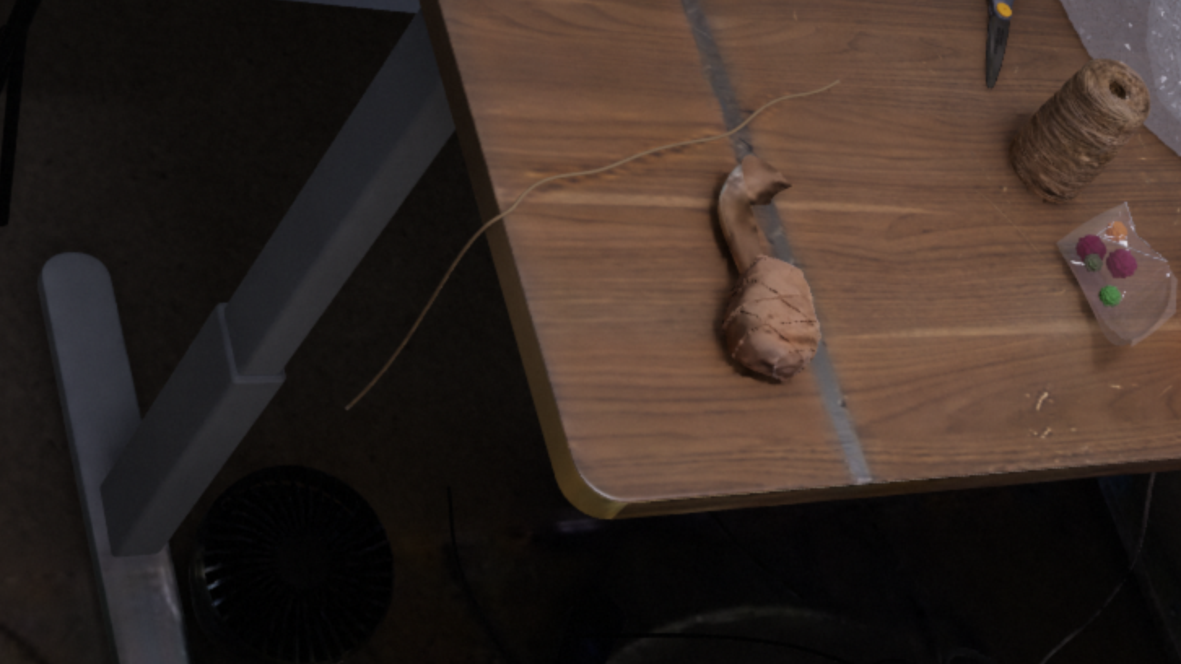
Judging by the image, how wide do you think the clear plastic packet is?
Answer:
About 0.06 m across.
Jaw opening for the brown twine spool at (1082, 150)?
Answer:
It's about 0.07 m across.
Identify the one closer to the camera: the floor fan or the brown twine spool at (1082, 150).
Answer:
Should be the brown twine spool.
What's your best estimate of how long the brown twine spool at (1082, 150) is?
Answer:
It measures roughly 0.12 m.
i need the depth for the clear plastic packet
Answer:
1.49 m or so.
